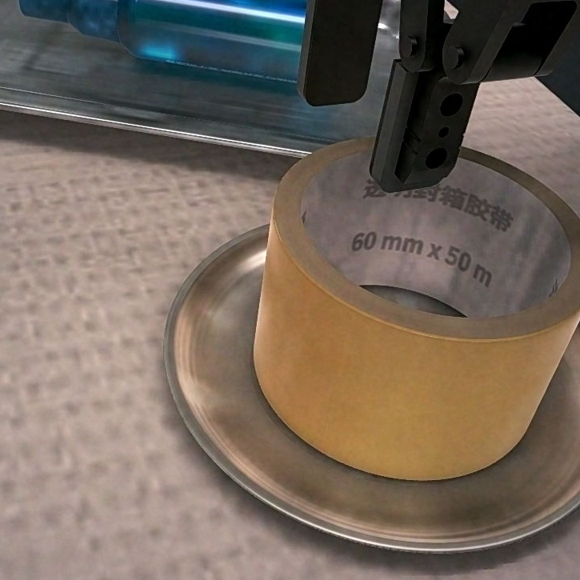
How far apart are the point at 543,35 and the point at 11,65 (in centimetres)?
27.3

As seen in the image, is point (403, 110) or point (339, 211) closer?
point (403, 110)

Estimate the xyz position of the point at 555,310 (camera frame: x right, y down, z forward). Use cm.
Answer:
(6.7, 0.5, 21.4)

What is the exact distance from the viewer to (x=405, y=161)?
225mm

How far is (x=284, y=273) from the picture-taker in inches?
8.77

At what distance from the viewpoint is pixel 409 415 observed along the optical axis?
0.22 m

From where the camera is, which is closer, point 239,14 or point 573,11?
point 573,11

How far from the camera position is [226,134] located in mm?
334

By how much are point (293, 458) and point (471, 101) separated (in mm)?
109

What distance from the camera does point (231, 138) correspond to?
33.2cm

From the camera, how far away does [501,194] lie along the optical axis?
26.2 cm

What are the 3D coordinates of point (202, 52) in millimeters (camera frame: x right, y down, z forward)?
(-40, -108, 385)

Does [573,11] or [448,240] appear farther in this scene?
[448,240]

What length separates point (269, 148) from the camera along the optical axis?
1.088 feet

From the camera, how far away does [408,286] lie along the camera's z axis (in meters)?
0.30

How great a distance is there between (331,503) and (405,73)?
0.11 meters

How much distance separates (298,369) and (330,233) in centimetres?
6.0
